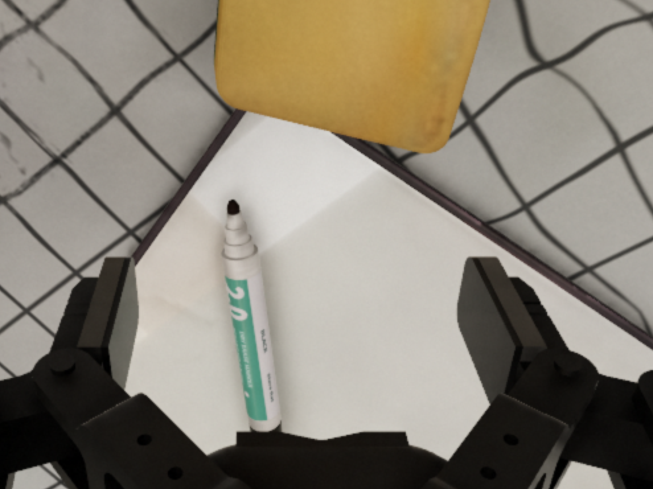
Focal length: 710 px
sideways move to the marker at pixel (257, 379) (meters): left by 0.009
the point at (28, 21) forward distance from tips along the approach axis (meters): 0.136
tool tip to the marker at pixel (257, 379) along axis (meters): 0.096
